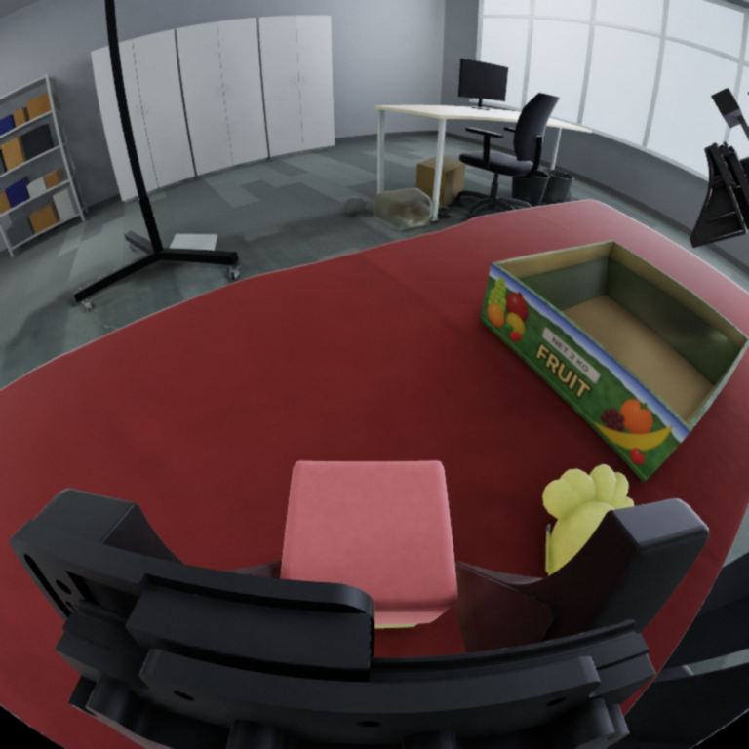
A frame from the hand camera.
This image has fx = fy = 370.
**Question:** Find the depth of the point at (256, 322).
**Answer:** 40.9 centimetres.

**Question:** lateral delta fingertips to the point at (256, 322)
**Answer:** 13.6 centimetres to the left.

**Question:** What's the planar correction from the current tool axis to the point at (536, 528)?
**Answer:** 12.0 centimetres to the right, 5.8 centimetres down.

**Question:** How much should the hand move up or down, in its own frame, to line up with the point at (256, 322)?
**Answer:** 4.3 centimetres up.

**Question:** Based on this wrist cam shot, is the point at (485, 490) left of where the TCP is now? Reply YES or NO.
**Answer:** NO.

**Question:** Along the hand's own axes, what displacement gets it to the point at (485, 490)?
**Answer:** 8.4 centimetres to the right, 4.3 centimetres down, 10.9 centimetres forward.

